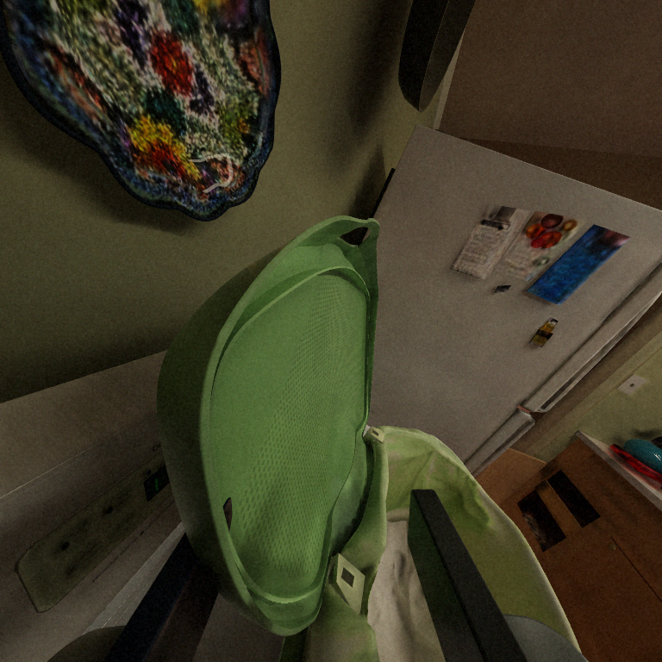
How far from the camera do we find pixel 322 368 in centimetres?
16.8

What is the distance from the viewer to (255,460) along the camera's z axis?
0.08 metres

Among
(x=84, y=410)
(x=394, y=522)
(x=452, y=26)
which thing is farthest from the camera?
(x=452, y=26)

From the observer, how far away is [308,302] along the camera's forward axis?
5.09 inches

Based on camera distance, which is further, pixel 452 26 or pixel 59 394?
pixel 452 26

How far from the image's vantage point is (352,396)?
0.25 metres

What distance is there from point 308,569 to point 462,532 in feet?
0.86

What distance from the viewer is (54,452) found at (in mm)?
116

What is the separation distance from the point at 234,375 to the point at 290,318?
0.05 meters

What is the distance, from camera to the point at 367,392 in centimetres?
28.9

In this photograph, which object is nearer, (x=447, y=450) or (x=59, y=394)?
(x=59, y=394)

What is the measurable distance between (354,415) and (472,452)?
0.78 metres

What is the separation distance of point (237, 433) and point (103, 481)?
14.6 centimetres

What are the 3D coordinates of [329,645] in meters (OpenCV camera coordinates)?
(-0.001, 0.156, 0.105)

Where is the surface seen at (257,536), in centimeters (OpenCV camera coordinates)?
(-2.9, 8.0, 8.2)

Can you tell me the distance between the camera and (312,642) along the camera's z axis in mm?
109

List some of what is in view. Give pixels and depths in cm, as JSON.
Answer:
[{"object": "fridge door", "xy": [519, 419], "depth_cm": 68.6}, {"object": "freezer door", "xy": [652, 292], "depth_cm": 52.6}, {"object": "bin", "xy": [272, 360], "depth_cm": 9.3}]

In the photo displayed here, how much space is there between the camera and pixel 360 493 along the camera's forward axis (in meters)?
0.19
